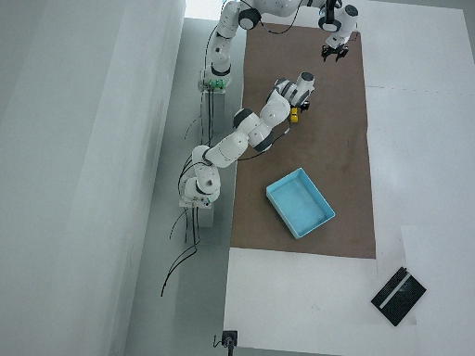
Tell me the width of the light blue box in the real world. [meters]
0.25
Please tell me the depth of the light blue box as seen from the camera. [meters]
1.95
